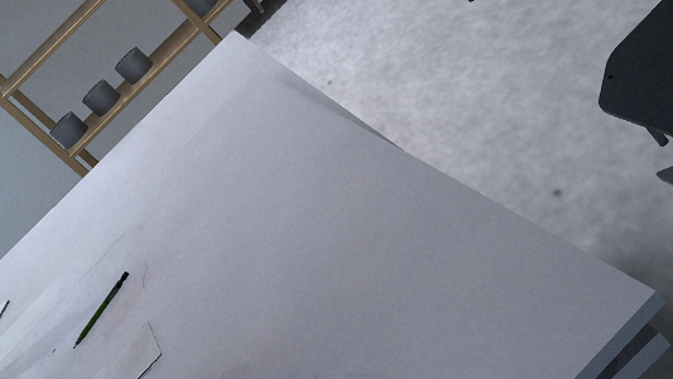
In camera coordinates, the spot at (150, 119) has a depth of 8.7 ft.
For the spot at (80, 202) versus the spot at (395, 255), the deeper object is the spot at (80, 202).
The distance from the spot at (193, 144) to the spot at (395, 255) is 3.2 ft.
